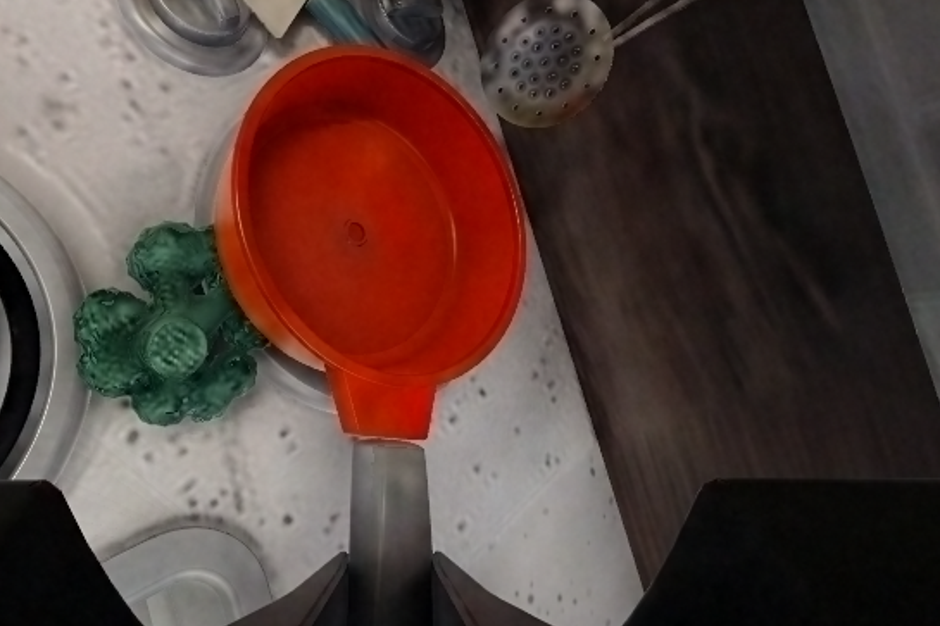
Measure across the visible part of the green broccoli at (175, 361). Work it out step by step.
True span ≈ 5.2 cm
Endpoints: (125, 256), (205, 423)
Apparent span = √((205 − 125)² + (423 − 256)²) = 185 px
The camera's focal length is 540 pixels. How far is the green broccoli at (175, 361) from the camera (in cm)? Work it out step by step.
Distance = focal length × true span / apparent span = 540 × 5.2 / 185 = 15.2 cm
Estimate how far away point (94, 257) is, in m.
0.168
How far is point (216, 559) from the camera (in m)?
0.166
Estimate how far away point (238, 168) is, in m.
0.116
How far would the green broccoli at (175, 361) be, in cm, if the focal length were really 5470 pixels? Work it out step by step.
Distance = focal length × true span / apparent span = 5470 × 5.2 / 185 = 153.8 cm
